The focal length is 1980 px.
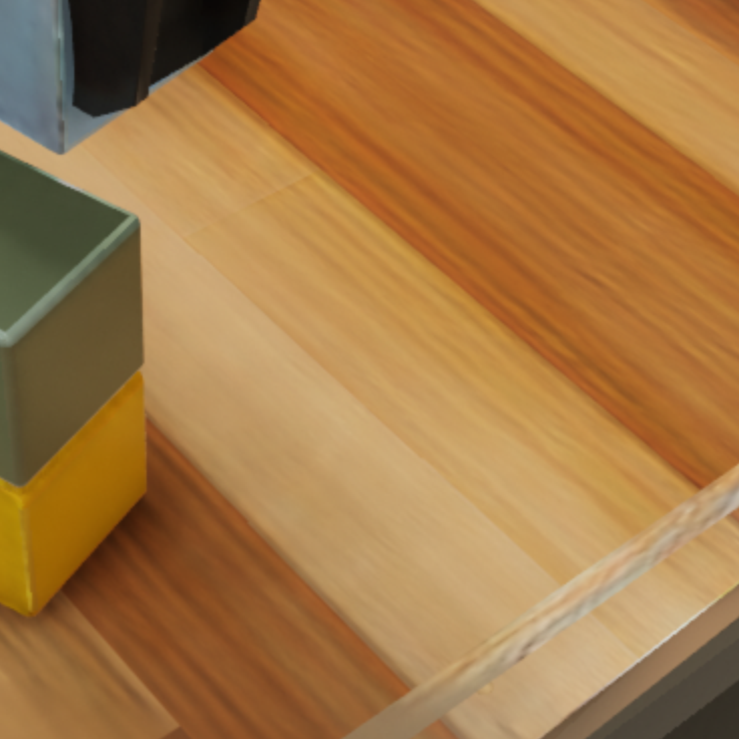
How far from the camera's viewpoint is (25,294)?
255 millimetres

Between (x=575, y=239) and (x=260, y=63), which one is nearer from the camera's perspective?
(x=575, y=239)

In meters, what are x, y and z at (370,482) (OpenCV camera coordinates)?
(0.000, 0.018, 0.315)

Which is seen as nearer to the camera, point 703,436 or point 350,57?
point 703,436

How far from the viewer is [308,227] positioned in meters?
0.355

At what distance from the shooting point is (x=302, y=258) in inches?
13.78

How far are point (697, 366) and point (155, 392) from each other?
0.302ft

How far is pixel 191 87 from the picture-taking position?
381mm

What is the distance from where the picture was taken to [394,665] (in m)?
0.292

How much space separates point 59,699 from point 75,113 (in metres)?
0.090

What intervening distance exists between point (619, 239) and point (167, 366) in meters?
0.087

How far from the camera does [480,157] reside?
0.372 metres

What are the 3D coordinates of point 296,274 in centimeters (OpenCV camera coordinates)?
(-1.3, -1.7, 34.7)

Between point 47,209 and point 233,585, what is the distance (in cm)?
6.8

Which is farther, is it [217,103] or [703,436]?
[217,103]

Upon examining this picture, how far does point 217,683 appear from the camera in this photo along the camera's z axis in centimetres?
28.8

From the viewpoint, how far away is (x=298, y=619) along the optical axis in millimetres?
296
